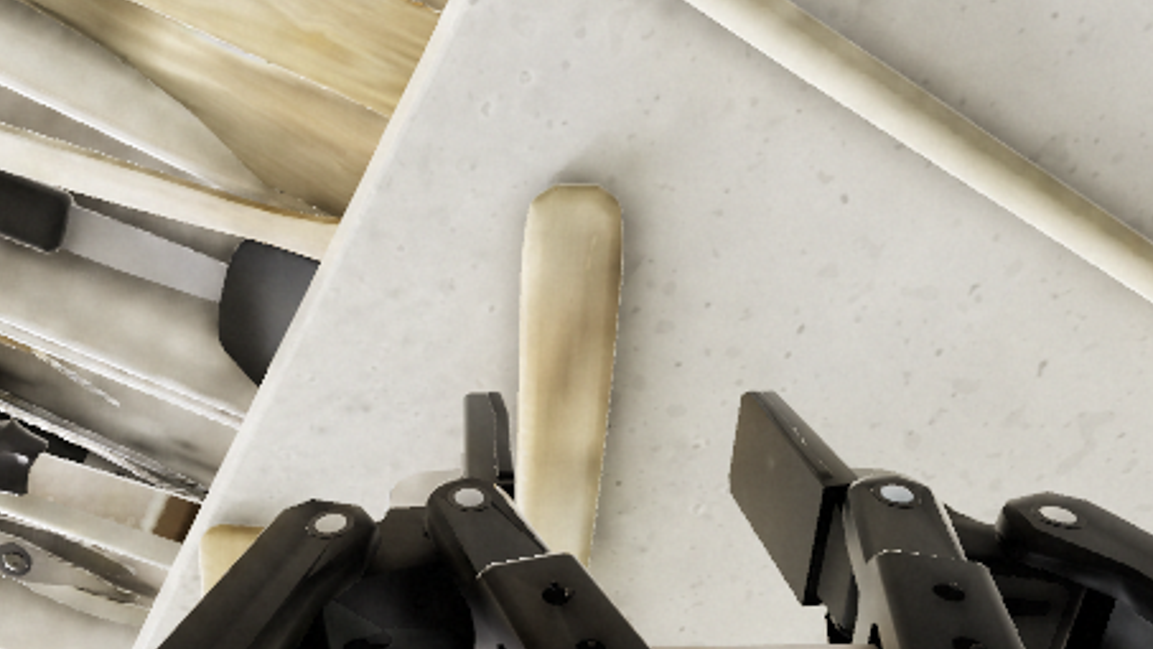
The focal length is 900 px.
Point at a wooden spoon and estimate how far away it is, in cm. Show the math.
Position in the image: (556, 344)
Edge pixels: (519, 373), (613, 377)
Size in pixels = √((613 - 519)² + (377 - 373)²) = 94 px
Physical size ≈ 2.4 cm
Depth = focal length × physical size / size in pixels = 900 × 2.4 / 94 = 23.0 cm
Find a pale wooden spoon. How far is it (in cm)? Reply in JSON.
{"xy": [925, 133], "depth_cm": 19.5}
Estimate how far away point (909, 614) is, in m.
0.09
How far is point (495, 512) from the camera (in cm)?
11.8
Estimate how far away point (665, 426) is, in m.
0.25
